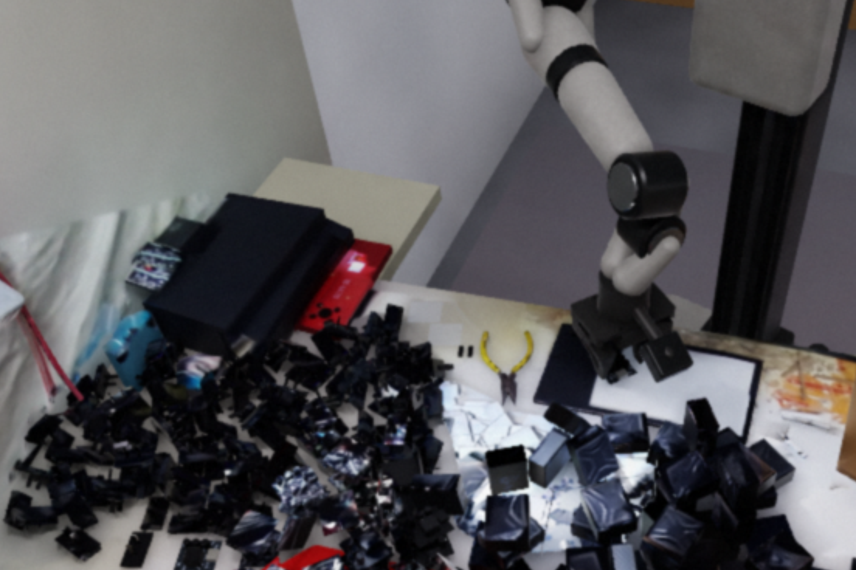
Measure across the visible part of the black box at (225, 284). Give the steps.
Real span ≈ 23.5 cm
Endpoints: (184, 348), (281, 201)
Span in the image = √((281 - 184)² + (348 - 201)²) = 176 px
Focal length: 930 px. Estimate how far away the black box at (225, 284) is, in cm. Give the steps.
Distance from the camera = focal length · real span / span in the image = 930 · 23.5 / 176 = 124.2 cm
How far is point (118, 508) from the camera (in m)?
1.011
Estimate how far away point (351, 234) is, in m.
1.263
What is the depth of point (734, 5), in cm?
110.6
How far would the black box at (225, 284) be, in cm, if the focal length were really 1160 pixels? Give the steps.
Distance from the camera = focal length · real span / span in the image = 1160 · 23.5 / 176 = 154.9 cm
